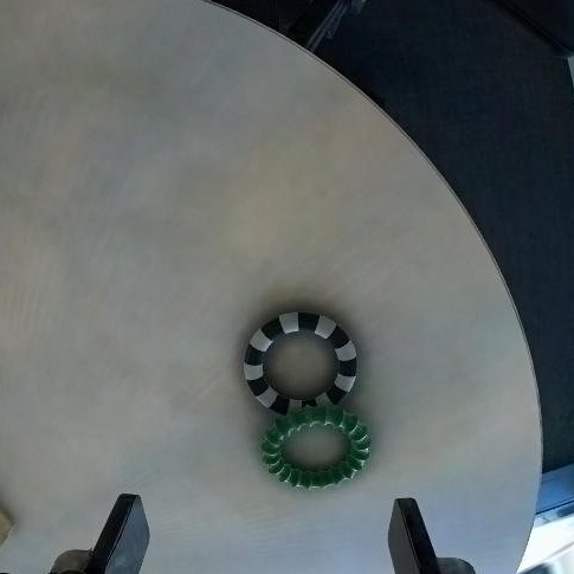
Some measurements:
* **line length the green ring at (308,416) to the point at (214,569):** 166 mm
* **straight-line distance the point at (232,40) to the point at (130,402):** 211 mm
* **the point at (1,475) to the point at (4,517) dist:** 44 mm
